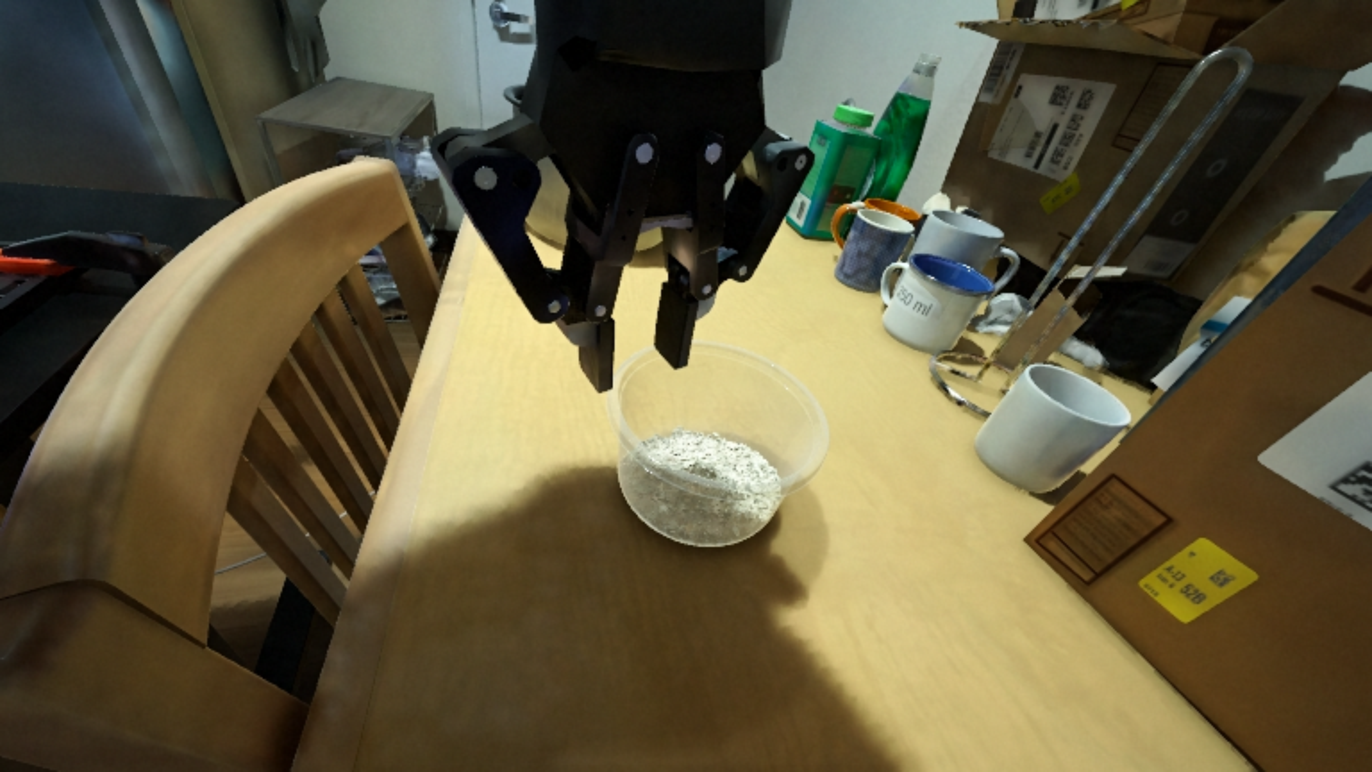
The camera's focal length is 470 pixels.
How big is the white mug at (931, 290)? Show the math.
Real size ≈ 12.6 cm
Edge pixels: (896, 341), (953, 260)
Apparent size = √((953 - 896)² + (341 - 260)²) = 99 px
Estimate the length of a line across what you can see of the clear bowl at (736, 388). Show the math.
Real size ≈ 13.1 cm
Edge pixels: (618, 457), (826, 421)
Apparent size = √((826 - 618)² + (457 - 421)²) = 211 px
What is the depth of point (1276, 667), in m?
0.243
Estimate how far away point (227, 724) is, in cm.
17.6
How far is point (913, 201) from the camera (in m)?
1.072
